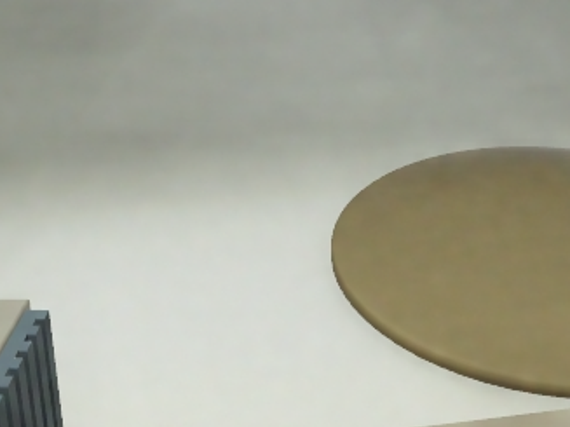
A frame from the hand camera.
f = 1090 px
Okay, how far behind the spot at pixel (542, 373) does the spot at pixel (368, 182) sit? -> roughly 0.074m
Can you tell me which is farther away, the round brown coaster at pixel (508, 241) or the spot at pixel (142, 39)? -> the spot at pixel (142, 39)
Find which of the spot at pixel (220, 222) and the spot at pixel (7, 88) lies farther from the camera. -> the spot at pixel (7, 88)
Along the viewing direction, how far away is the spot at pixel (35, 140)? -> roughly 0.292m
Can you tell how far the spot at pixel (436, 196) is from the camera? -> roughly 0.254m
